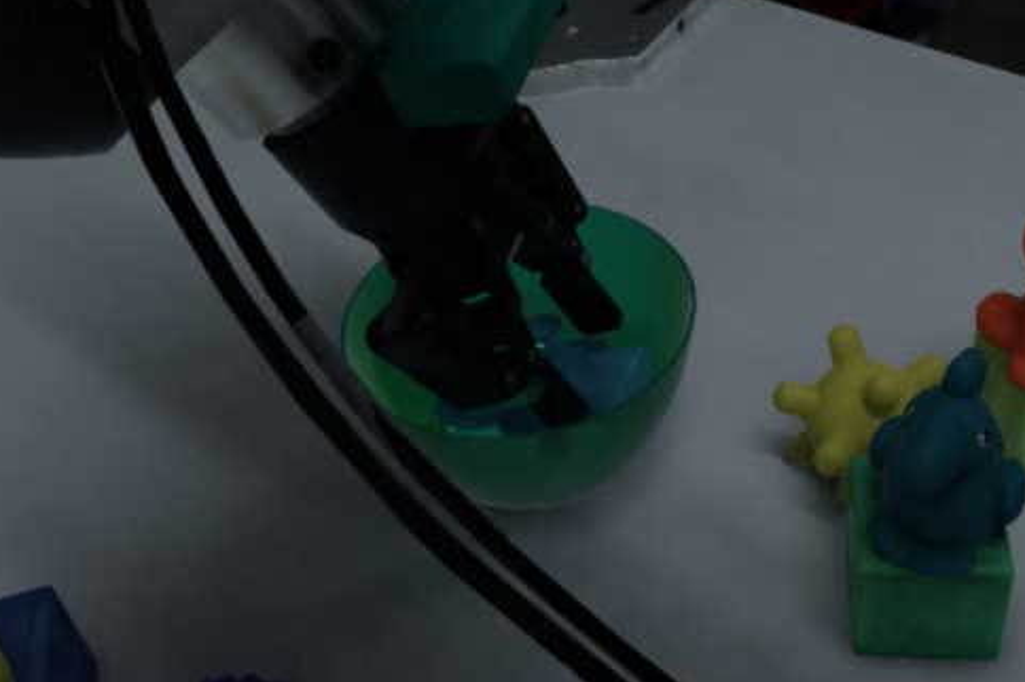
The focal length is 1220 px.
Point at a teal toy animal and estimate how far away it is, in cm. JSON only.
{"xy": [937, 469], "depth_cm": 39.1}
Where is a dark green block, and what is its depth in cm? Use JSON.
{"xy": [911, 623], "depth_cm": 44.9}
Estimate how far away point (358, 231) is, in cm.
46.1
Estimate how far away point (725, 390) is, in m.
0.58
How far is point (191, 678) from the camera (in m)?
0.49
